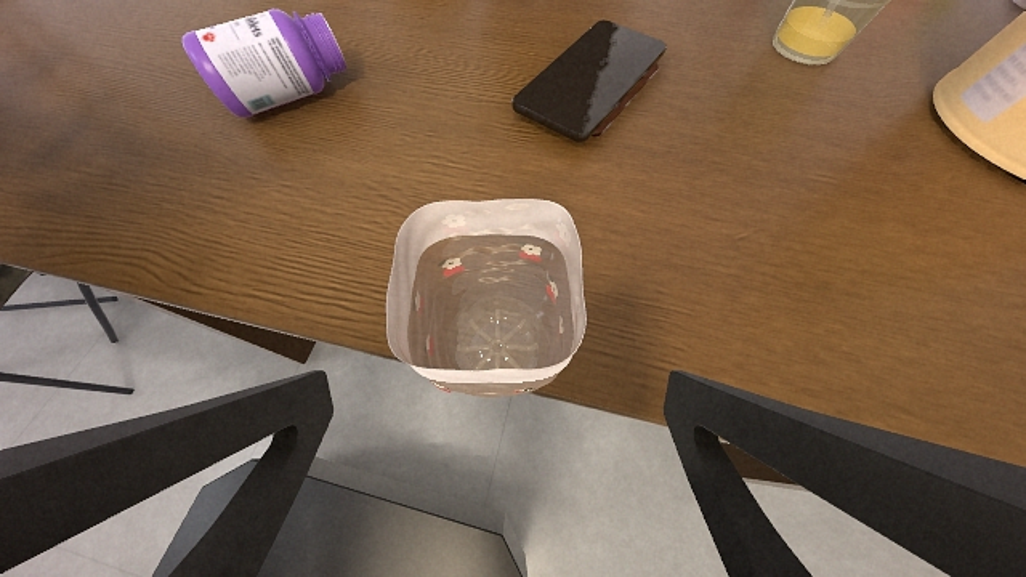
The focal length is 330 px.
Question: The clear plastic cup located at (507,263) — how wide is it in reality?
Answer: 0.068m

